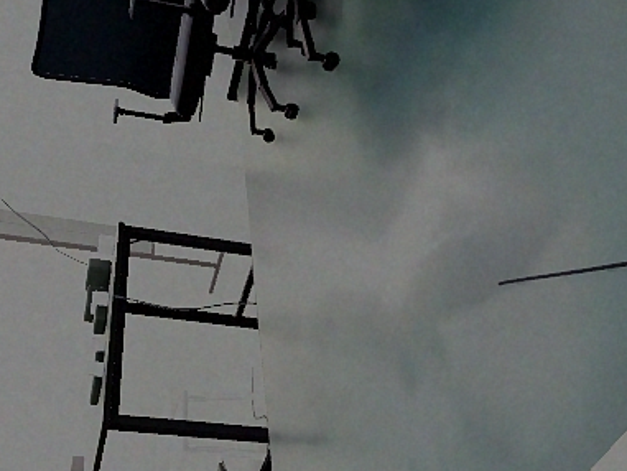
The point at (621, 71) — depth?
A. 0.6m
B. 2.5m
C. 1.2m
D. 5.0m
Answer: C. 1.2m
I'd like the distance from the camera to the point at (524, 228).
A. 0.7m
B. 1.4m
C. 0.3m
Answer: B. 1.4m
Is the distance from the camera to the point at (492, 73) smaller than the distance from the camera to the point at (535, 417)?
A. Yes
B. No
Answer: B. No
Distance between the point at (524, 228) and the point at (621, 71) please
(Unit: meters)
Answer: 0.3m.
The point at (575, 88) is how far from the camera?
A. 3.6m
B. 1.4m
C. 2.2m
D. 0.8m
Answer: B. 1.4m
From where this photo was taken, how far away is the point at (515, 282)?
A. 1.4m
B. 2.7m
C. 0.8m
D. 0.4m
Answer: A. 1.4m
What's the length of the vector from the point at (538, 145) to the point at (492, 73)?
A. 2.5m
B. 0.6m
C. 0.3m
D. 1.2m
Answer: C. 0.3m
How far away does the point at (538, 145) sit from the point where this was shot?
A. 1.4m
B. 2.3m
Answer: A. 1.4m
